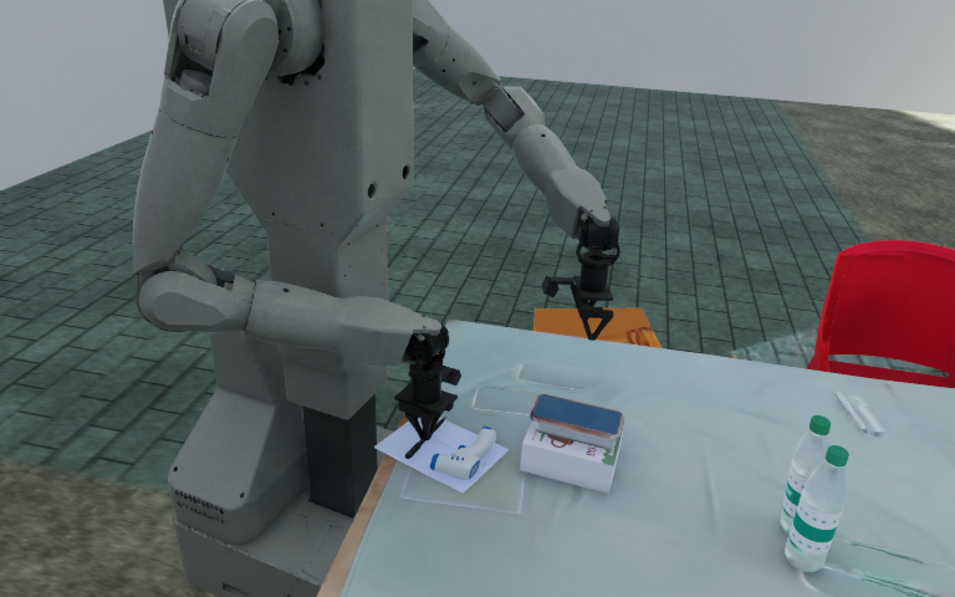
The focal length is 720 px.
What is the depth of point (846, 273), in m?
2.123
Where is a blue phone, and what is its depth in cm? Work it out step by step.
Location: (583, 412)
Endpoints: (533, 406), (622, 427)
Span in the image = √((622 - 533)² + (427 - 406)²) = 91 px
Real span ≈ 17.1 cm
Distance = focal length · real span / span in the image = 720 · 17.1 / 91 = 135.3 cm
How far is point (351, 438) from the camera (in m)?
1.534
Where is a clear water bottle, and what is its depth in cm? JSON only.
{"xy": [813, 549], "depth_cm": 115.6}
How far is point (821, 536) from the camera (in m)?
1.143
